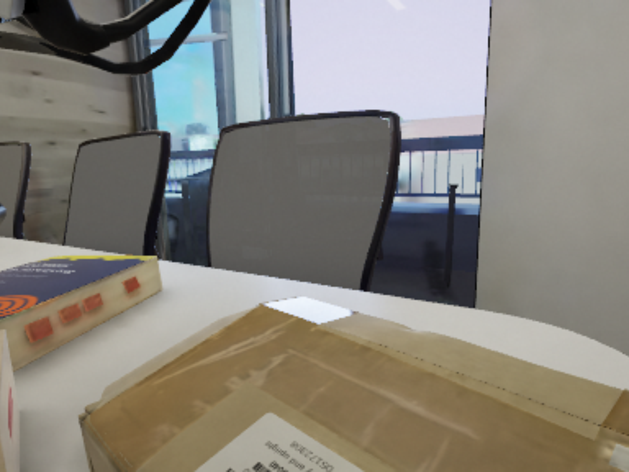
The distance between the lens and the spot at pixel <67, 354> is 0.38 m.
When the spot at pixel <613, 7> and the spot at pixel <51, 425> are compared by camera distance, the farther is the spot at pixel <613, 7>.
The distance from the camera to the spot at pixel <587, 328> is 1.54 m.
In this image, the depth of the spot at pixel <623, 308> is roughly 1.48 m.
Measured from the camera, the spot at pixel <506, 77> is 1.51 m away.
